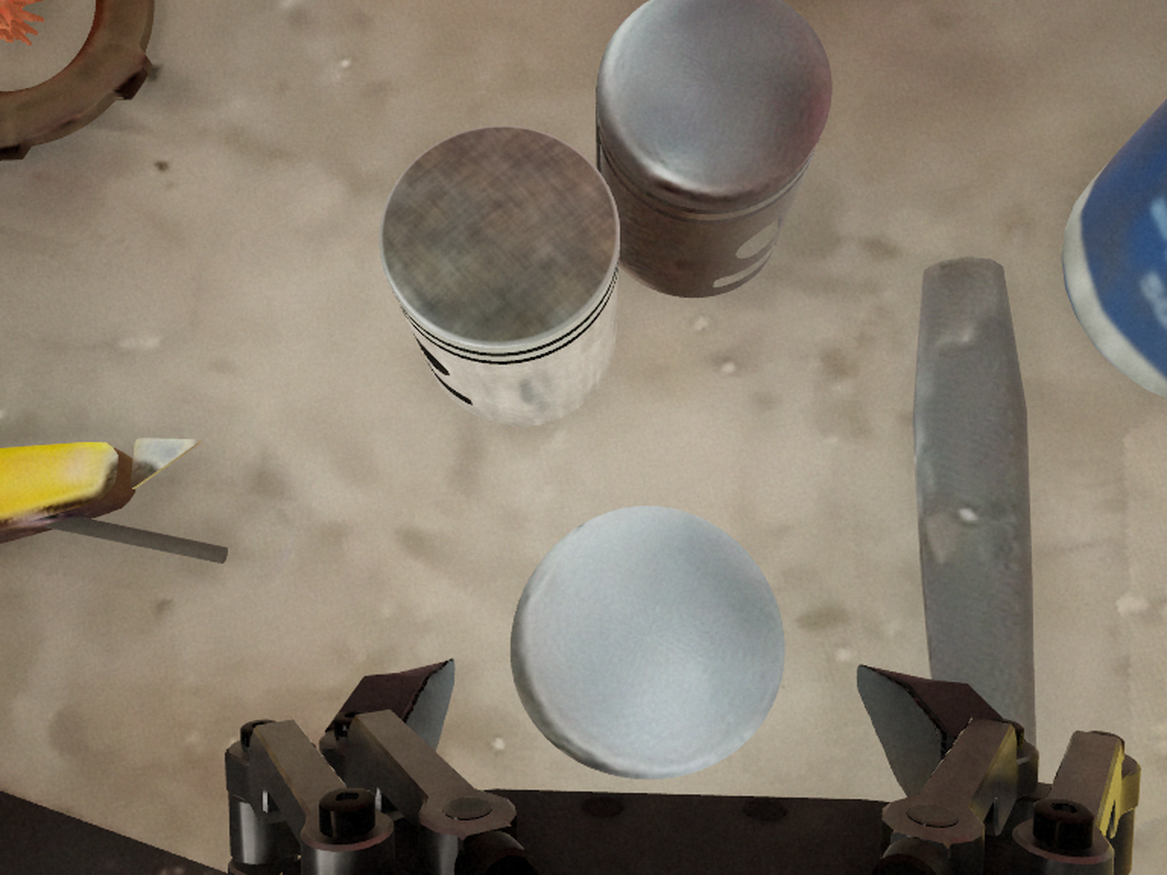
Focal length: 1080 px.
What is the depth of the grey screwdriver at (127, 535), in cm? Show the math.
Actual size ≈ 4.7 cm
Endpoints: (57, 521), (227, 555)
Size in the image = √((227 - 57)² + (555 - 521)²) = 173 px
Distance = focal length × actual size / size in the image = 1080 × 4.7 / 173 = 29.3 cm
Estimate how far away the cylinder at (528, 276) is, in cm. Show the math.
Actual size ≈ 5.3 cm
Endpoints: (385, 276), (618, 276)
Size in the image = 618 - 385 = 233 px
Distance = focal length × actual size / size in the image = 1080 × 5.3 / 233 = 24.6 cm
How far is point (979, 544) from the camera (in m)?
0.27
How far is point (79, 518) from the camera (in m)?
0.29
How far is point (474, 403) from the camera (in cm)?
29.3
